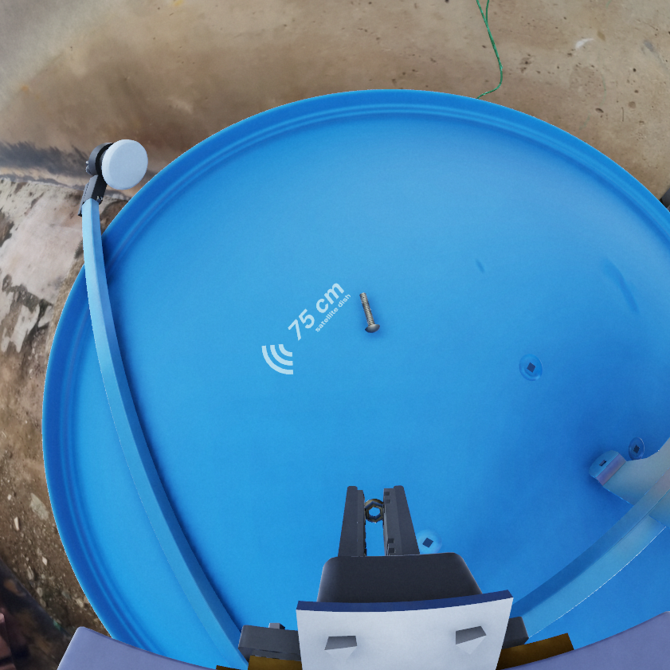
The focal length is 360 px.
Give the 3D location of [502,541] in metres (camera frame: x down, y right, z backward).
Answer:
(0.135, 0.109, -0.188)

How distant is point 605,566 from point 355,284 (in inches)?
9.16

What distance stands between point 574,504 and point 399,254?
0.222 m

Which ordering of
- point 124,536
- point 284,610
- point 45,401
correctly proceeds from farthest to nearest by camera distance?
point 45,401
point 124,536
point 284,610

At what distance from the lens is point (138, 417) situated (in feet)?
0.783

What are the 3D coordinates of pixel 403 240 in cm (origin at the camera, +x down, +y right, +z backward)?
(-7.1, 5.0, -25.5)

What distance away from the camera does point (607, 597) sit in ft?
0.535

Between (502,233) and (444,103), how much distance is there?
0.186 metres

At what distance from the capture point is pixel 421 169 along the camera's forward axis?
0.281 m

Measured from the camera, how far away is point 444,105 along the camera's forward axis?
12.66 inches

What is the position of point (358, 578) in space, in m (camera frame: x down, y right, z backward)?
(0.035, 0.003, -0.043)

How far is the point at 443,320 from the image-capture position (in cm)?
23.3

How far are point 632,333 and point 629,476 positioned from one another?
13.1 centimetres

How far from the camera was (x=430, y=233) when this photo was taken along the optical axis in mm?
256

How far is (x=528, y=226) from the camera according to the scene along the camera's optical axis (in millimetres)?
255

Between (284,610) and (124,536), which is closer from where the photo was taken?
(284,610)

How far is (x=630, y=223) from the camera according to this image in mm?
266

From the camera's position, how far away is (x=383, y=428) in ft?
0.709

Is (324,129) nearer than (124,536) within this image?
No

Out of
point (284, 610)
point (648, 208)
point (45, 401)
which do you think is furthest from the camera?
point (648, 208)

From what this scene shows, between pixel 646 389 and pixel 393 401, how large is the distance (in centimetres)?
21.4

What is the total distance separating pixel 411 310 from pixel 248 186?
0.606 feet
